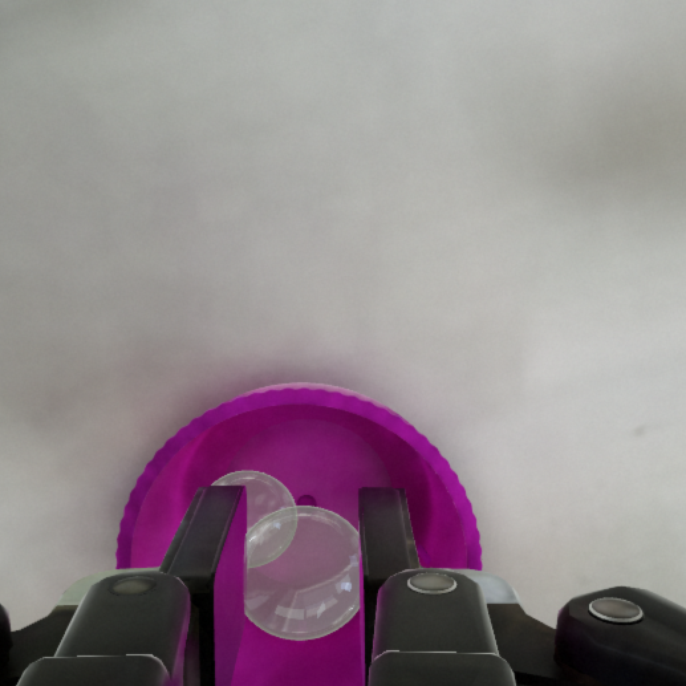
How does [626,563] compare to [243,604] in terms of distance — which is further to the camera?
[626,563]

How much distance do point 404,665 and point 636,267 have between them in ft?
0.398

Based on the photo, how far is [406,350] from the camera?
0.183m

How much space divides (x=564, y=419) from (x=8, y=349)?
10.9cm

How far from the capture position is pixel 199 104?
0.575 feet

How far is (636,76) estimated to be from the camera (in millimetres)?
174

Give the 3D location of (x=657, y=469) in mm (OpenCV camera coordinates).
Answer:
(62, 25, 186)

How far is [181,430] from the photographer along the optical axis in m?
0.149

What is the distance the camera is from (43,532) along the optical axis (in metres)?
0.189

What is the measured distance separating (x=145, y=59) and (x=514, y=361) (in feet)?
0.296

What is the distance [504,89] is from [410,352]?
5.2cm

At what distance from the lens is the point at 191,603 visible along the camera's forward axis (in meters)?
0.111

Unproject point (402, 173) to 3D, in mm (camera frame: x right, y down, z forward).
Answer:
(11, -32, 177)

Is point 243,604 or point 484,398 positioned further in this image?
point 484,398

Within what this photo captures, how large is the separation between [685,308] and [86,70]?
0.400ft

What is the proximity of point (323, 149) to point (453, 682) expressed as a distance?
0.120 metres

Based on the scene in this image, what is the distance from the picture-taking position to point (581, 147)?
0.176 metres

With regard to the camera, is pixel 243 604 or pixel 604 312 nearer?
pixel 243 604

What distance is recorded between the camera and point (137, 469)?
187mm

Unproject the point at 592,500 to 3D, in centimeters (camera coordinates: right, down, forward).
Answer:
(5.0, 3.1, 18.7)

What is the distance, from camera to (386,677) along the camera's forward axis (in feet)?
0.249
